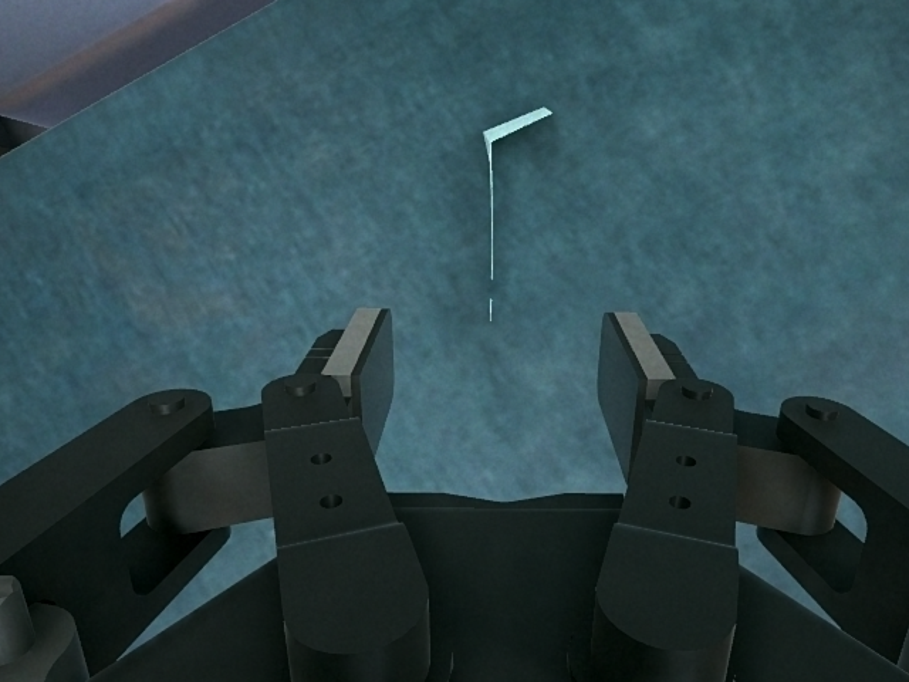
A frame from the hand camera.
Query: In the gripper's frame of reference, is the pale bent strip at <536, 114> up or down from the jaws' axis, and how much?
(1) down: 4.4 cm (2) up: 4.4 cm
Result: (2)
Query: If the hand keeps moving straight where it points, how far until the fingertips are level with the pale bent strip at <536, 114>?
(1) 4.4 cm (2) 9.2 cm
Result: (2)
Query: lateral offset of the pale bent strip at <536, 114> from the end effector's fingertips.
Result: right: 1.4 cm
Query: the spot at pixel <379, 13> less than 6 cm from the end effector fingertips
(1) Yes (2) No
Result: (2)
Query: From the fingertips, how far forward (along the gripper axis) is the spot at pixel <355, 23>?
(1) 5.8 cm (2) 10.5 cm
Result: (2)
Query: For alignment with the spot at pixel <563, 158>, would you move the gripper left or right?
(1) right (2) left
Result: (1)
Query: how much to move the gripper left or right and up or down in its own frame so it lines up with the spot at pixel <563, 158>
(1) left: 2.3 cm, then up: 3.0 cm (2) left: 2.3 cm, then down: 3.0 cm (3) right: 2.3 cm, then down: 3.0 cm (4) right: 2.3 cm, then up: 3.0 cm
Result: (4)
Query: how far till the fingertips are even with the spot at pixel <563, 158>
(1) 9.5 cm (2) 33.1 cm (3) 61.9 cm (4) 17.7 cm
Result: (1)
